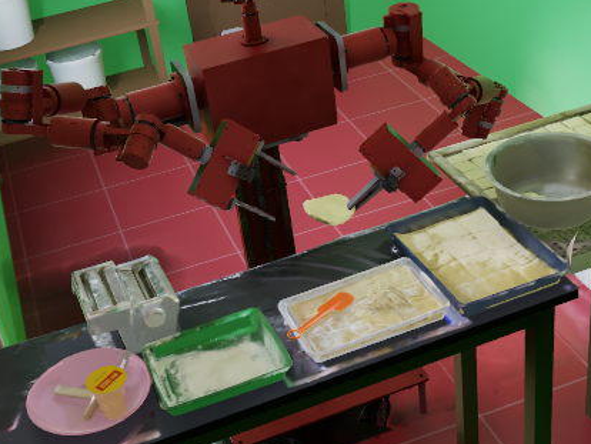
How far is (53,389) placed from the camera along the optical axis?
1.855 meters

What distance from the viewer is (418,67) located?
2.295m

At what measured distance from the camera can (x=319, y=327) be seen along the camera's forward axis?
74.60 inches

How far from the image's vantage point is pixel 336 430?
2672mm

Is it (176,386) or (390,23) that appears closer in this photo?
(176,386)

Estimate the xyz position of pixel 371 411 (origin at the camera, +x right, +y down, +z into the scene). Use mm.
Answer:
(217, 538, 2709)

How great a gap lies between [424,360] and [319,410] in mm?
703

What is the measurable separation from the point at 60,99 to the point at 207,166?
35.6 cm

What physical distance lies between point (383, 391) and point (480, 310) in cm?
75.0

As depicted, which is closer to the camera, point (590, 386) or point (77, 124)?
point (77, 124)

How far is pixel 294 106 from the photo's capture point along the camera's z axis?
2.221 metres

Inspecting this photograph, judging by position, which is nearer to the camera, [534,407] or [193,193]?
[193,193]

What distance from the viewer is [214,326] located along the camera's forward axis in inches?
75.76

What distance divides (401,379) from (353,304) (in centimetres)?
74.6

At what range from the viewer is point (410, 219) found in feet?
7.020

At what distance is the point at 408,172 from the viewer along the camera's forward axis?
1.920 m

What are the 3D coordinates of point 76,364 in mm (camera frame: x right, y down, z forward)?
(-436, 284, 1893)
